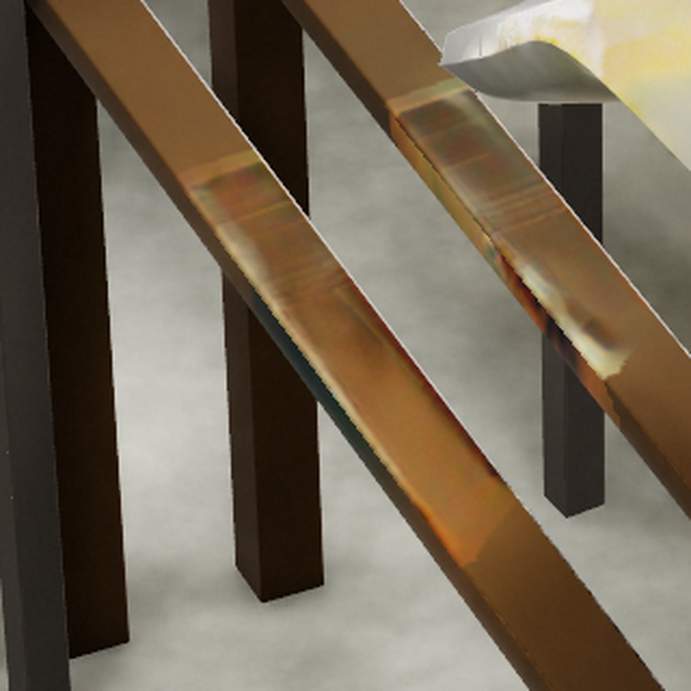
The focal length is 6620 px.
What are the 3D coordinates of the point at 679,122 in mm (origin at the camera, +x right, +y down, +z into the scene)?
(151, -101, 2999)

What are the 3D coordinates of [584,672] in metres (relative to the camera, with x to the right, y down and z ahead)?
(0.118, 0.162, 3.285)

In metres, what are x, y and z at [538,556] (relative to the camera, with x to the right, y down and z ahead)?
(0.098, 0.107, 3.362)

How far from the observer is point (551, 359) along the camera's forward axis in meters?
4.192

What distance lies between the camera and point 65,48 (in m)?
3.778

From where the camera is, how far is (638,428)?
11.330 ft

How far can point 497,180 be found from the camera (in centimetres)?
363.3

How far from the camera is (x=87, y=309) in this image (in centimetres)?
400.1

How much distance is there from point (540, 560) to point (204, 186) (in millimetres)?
383

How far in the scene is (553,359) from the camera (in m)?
4.189

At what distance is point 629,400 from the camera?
11.372 feet

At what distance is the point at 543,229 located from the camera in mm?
3593

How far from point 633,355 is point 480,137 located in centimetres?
22.1

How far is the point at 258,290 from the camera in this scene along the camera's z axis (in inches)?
140.13
